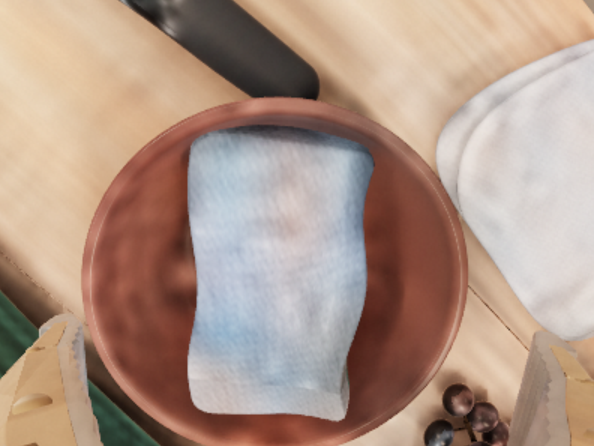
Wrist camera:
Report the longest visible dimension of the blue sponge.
approx. 11.5 cm

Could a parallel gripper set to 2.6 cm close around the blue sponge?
no

